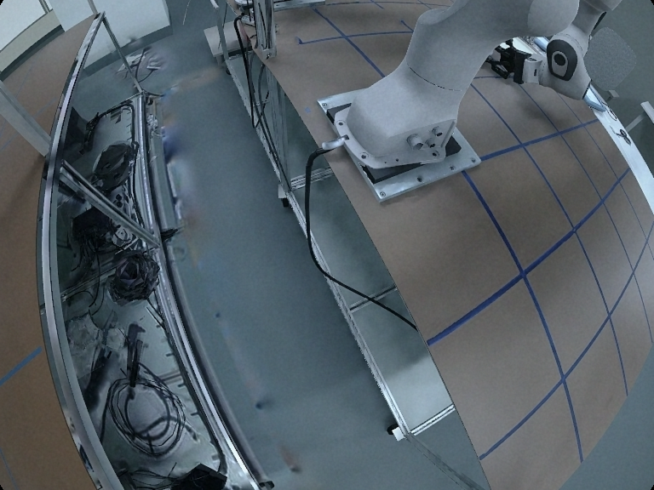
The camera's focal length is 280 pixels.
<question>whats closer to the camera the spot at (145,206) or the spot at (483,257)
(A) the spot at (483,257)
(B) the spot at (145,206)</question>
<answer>A</answer>
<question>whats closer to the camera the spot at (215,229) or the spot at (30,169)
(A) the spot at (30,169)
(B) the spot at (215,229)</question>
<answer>A</answer>
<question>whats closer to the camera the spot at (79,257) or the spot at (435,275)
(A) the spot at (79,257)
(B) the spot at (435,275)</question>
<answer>B</answer>
